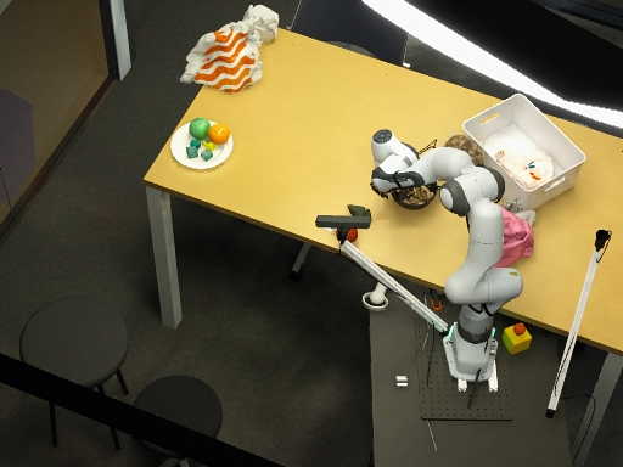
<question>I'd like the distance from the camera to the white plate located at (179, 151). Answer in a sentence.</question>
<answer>Along the camera's viewing axis, the white plate located at (179, 151) is 5.01 m out.</answer>
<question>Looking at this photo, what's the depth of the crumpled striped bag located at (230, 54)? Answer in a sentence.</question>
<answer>From the lens, the crumpled striped bag located at (230, 54) is about 5.15 m away.</answer>
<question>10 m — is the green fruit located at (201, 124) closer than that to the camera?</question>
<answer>Yes.</answer>
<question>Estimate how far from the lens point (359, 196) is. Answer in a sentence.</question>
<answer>The camera's distance to point (359, 196) comes out to 4.92 m.</answer>
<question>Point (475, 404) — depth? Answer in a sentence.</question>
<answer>The distance from the camera to point (475, 404) is 4.52 m.</answer>
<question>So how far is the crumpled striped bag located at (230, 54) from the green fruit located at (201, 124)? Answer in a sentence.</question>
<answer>distance from the crumpled striped bag located at (230, 54) to the green fruit located at (201, 124) is roughly 0.33 m</answer>
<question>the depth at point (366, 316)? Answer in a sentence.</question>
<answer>In camera coordinates, point (366, 316) has a depth of 5.80 m.</answer>
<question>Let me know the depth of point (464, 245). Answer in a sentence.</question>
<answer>The distance between the lens and point (464, 245) is 4.80 m.</answer>
